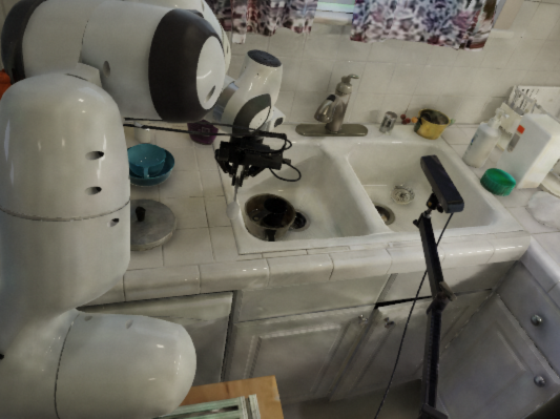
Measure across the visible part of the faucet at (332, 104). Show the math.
True span ≈ 13.6 cm
Opposite edges: (326, 127), (337, 89)
Span in the image = √((337 − 326)² + (127 − 89)²) = 40 px
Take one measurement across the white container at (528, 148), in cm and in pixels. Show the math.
True span ≈ 15.3 cm
Opposite edges: (511, 136), (552, 166)
Span in the image = √((552 − 511)² + (166 − 136)²) = 51 px
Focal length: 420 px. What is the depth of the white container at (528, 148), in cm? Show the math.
Depth = focal length × true span ÷ span in the image = 420 × 15.3 ÷ 51 = 126.0 cm
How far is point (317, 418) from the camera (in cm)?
163.9
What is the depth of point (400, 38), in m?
1.284
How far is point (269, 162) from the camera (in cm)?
88.9
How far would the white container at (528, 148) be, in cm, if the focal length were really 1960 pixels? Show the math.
Depth = focal length × true span ÷ span in the image = 1960 × 15.3 ÷ 51 = 588.0 cm
